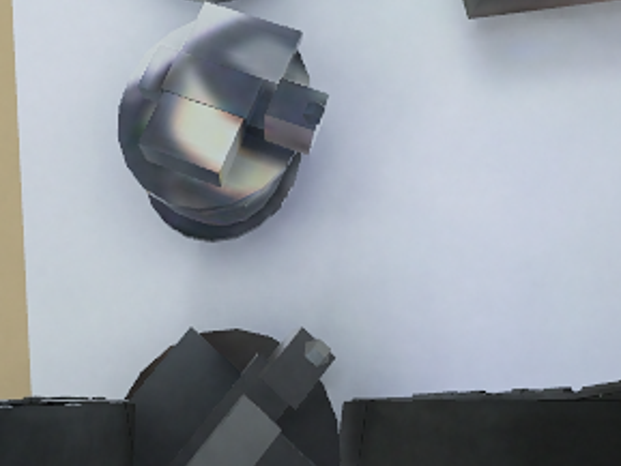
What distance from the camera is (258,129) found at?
3.19 inches

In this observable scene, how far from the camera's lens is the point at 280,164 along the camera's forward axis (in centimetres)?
8.3

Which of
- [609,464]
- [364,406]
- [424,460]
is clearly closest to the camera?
[609,464]

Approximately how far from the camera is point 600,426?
0.03 meters

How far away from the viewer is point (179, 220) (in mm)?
99

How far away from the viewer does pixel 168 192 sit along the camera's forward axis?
3.15 inches

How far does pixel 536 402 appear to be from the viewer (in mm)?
30

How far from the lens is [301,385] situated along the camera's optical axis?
64mm

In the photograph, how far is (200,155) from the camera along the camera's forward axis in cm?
7.5

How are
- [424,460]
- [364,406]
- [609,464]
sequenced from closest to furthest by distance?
[609,464] < [424,460] < [364,406]

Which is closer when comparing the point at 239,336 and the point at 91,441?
the point at 91,441

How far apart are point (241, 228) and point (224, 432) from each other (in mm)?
45

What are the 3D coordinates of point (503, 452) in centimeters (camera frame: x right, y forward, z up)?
(1.2, 3.4, -1.4)

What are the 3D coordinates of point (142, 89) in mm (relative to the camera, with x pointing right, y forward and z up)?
(-27, 81, 23)

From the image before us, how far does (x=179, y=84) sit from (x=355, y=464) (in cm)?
6.2

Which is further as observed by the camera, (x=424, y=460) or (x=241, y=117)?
(x=241, y=117)

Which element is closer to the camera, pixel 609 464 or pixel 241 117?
pixel 609 464

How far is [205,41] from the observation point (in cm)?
8.5

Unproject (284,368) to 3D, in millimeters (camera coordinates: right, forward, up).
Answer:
(-4, 64, -17)

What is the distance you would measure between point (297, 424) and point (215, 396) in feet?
0.04

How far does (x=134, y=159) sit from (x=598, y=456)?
0.07 meters

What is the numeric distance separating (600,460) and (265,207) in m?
0.08
